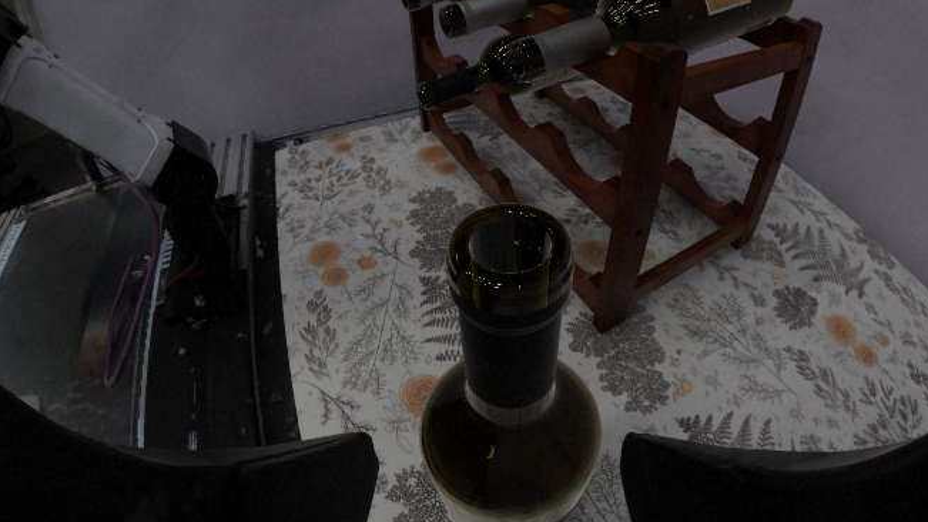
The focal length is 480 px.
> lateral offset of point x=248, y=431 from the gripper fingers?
21.7 cm left
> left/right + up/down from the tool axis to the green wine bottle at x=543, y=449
1.6 cm right, 4.6 cm down
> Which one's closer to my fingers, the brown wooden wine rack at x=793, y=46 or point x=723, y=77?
Point x=723, y=77
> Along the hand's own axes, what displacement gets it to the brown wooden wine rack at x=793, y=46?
25.2 cm right, 8.8 cm up, 29.0 cm forward
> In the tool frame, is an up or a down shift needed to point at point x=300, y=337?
Down
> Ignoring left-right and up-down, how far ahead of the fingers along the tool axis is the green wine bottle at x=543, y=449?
3.2 cm
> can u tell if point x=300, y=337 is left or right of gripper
Left
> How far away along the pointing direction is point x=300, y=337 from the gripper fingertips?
27.5 cm
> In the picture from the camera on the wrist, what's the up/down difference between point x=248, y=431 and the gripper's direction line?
22.2 cm down
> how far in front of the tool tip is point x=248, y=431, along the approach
17.1 cm
